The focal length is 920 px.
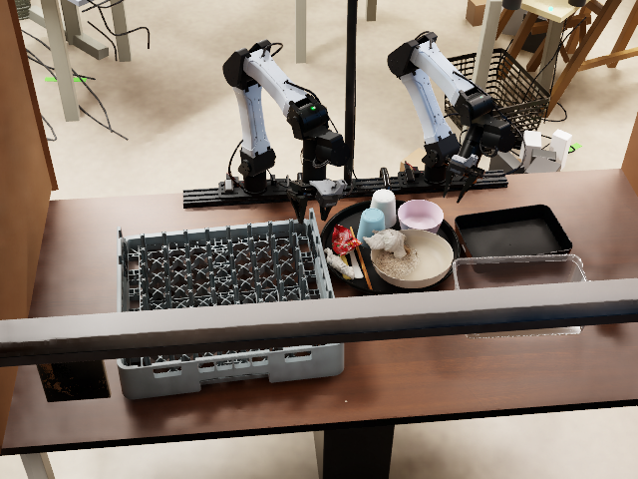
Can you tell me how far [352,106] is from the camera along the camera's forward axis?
2.360 metres

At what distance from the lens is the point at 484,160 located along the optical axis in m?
3.882

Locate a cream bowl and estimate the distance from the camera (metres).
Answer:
(441, 261), 2.314 metres

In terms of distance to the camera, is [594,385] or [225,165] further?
[225,165]

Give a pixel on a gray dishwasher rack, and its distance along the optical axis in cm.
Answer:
[240,232], 237.4 cm

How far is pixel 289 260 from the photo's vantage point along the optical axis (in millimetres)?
2310

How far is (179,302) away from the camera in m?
2.219

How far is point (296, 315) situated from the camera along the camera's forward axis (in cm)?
167.9

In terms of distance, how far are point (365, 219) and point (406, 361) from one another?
0.411 m

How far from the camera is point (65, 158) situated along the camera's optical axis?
12.650 feet

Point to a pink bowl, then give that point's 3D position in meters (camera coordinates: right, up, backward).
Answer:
(420, 212), at (0.271, 0.073, -2.459)

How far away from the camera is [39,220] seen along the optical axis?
236.8 cm

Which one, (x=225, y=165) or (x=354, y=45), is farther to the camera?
(x=225, y=165)

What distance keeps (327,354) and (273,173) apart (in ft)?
6.141

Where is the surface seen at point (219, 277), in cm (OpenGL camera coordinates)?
(-24.5, -9.5, -226.6)

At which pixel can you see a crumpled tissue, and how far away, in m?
[345,270], 2.284 m

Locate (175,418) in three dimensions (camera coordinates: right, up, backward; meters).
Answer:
(-0.307, -0.385, -1.973)

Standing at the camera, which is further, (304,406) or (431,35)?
(431,35)

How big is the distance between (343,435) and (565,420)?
84.4 cm

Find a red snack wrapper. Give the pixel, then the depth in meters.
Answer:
(347,241), 2.349 meters

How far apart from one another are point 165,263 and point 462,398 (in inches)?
29.97

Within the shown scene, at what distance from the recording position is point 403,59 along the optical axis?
2372mm
